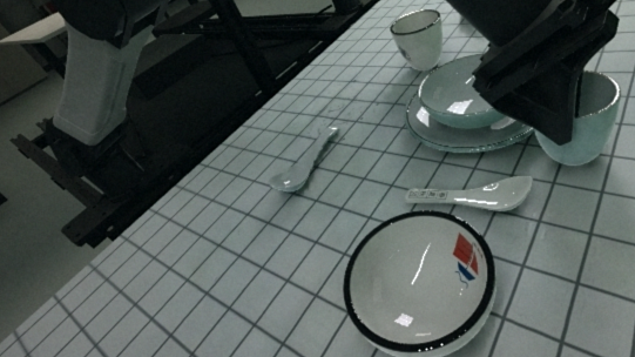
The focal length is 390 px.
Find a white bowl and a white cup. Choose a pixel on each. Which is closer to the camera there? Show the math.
White bowl: pixel (421, 260), depth ≈ 33.4 cm
White cup: pixel (420, 46), depth ≈ 56.2 cm
Compare the depths: 33.4 < 56.2
Answer: white bowl
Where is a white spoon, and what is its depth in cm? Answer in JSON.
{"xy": [507, 192], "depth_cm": 37.2}
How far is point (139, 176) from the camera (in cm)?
58.5
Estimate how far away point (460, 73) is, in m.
0.51
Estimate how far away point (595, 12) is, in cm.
23.7
